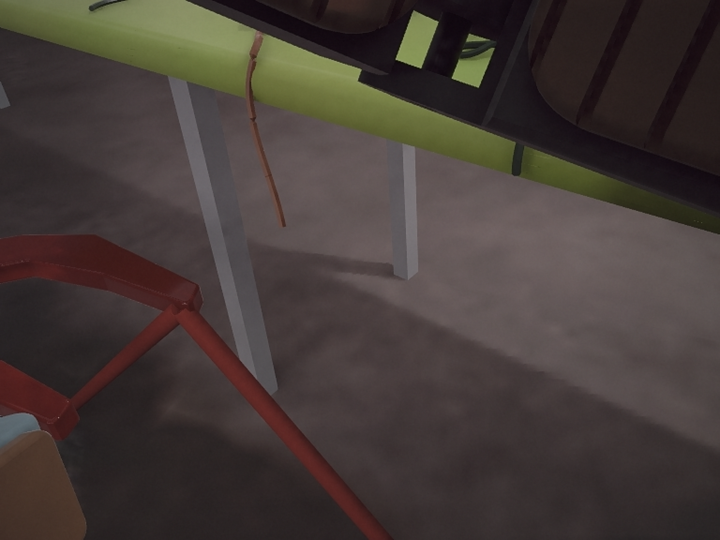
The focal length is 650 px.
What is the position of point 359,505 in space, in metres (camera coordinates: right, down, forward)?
(-0.001, 0.273, 0.749)

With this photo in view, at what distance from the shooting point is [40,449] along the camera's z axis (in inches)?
3.60

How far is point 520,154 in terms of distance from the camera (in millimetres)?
331

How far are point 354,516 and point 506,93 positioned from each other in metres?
0.77

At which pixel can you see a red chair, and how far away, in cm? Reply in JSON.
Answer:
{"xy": [49, 411], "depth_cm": 54.0}

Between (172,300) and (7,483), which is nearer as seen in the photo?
(7,483)

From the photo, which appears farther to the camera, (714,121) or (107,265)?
(107,265)

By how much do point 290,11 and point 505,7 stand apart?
0.71 inches

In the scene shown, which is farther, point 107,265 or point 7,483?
point 107,265

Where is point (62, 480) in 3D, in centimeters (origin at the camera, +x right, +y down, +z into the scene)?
(-4.3, 3.1, 9.4)

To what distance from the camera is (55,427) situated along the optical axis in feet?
1.75

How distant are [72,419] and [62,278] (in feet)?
0.76

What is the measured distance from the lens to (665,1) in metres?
0.03

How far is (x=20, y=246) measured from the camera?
0.76m

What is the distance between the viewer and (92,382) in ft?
3.06

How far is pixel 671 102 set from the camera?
1.30 inches

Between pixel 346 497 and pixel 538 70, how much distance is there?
0.75 metres

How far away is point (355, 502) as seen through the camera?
74.6 centimetres
